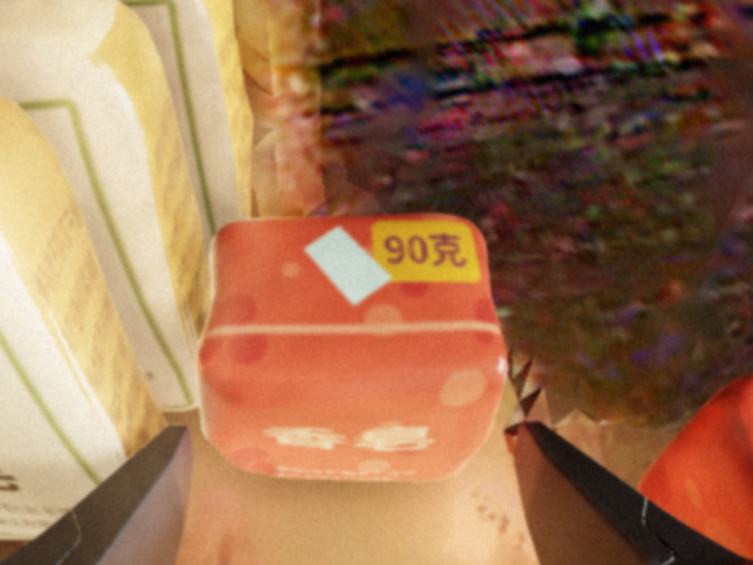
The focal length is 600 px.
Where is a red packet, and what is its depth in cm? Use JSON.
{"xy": [398, 306], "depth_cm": 12.2}
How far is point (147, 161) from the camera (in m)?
0.096
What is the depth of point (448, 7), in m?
0.126
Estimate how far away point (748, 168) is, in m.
0.100
